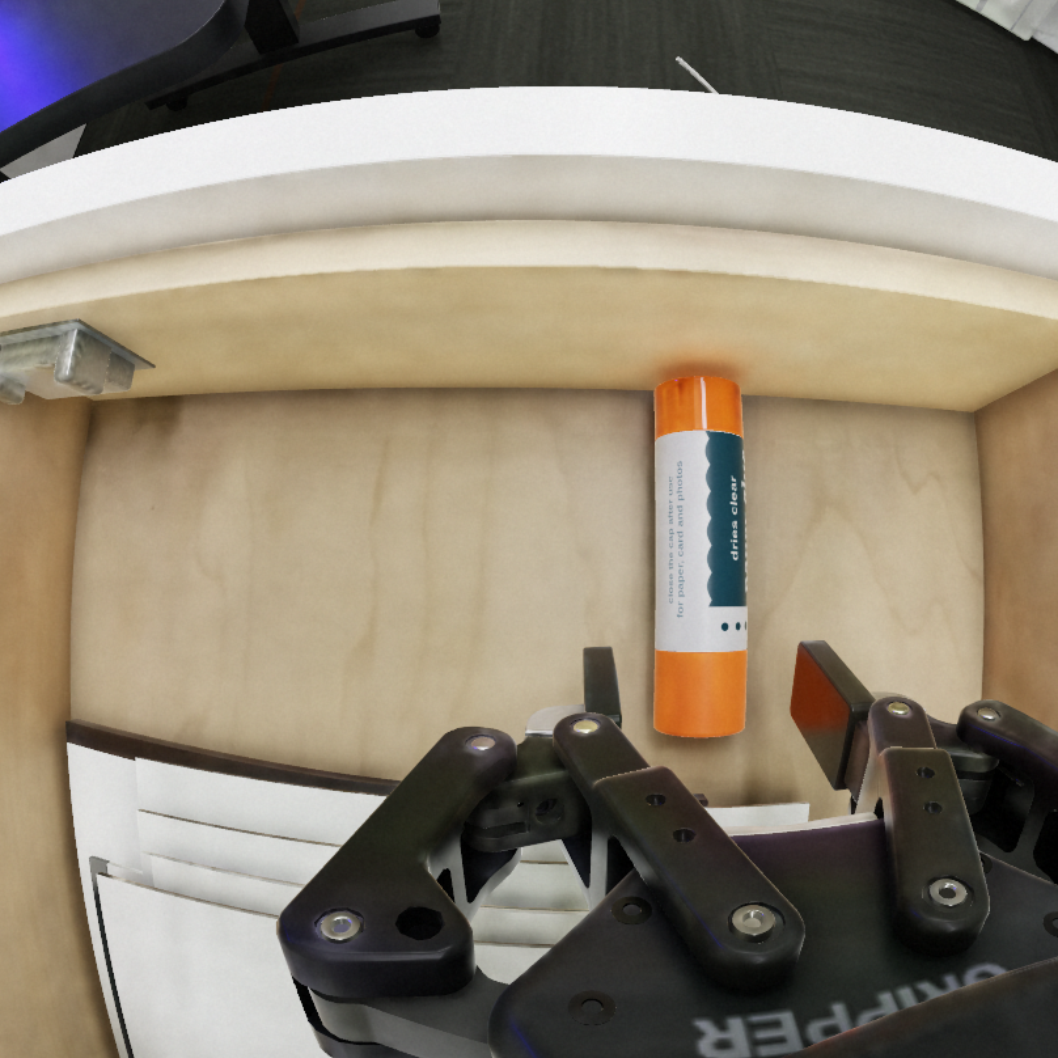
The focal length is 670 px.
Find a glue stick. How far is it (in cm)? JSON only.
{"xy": [712, 555], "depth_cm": 18.1}
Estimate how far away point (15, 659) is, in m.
0.175
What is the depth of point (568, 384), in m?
0.212
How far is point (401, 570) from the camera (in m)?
0.209
